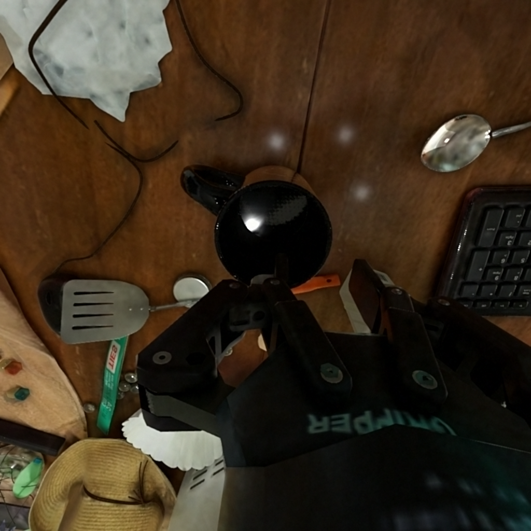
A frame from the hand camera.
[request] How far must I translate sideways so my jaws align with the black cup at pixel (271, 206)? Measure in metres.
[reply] 0.032m left
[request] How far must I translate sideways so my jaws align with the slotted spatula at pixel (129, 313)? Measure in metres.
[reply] 0.194m left
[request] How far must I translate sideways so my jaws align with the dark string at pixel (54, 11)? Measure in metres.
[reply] 0.167m left
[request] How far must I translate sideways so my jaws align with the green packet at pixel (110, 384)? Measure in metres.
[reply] 0.254m left
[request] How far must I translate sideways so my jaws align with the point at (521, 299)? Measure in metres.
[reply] 0.237m right
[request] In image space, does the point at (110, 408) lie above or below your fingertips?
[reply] below
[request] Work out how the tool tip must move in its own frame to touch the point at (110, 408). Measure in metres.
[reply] 0.263m left; 0.280m down; 0.099m forward
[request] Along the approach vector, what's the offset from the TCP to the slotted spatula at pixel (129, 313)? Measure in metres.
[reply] 0.092m
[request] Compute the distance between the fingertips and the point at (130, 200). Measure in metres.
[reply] 0.214m
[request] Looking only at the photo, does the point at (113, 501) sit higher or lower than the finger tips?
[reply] lower
